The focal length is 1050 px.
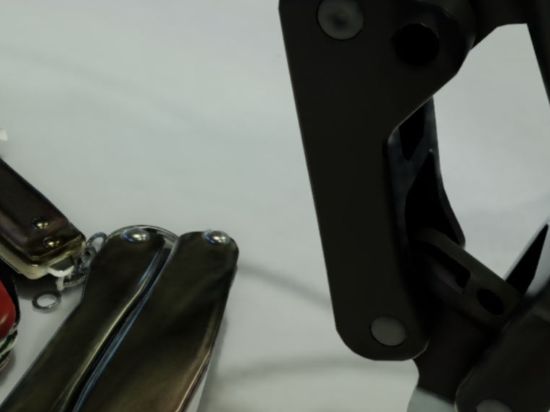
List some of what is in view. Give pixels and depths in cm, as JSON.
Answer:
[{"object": "multitool", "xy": [119, 350], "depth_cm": 21.9}]

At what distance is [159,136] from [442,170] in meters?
0.095

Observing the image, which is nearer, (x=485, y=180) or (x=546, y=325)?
(x=546, y=325)

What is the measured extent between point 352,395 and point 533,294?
0.119m

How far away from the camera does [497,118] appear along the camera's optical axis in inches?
15.43

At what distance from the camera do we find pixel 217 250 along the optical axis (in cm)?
25.5

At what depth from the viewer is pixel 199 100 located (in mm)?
353

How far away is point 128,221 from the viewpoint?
0.288 m

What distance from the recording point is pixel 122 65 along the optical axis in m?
0.361

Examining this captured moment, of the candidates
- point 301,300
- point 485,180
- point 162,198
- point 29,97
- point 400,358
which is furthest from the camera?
point 485,180

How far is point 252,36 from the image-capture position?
0.404 meters

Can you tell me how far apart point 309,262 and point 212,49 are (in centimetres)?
12.5

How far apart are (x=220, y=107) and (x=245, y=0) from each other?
94 mm

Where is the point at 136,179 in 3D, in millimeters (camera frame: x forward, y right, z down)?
(306, -40, -8)

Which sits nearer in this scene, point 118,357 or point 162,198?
point 118,357

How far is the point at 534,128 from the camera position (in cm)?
39.2

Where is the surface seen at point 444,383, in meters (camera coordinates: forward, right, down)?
(0.159, 0.026, 0.027)

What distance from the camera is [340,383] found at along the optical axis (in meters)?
0.253
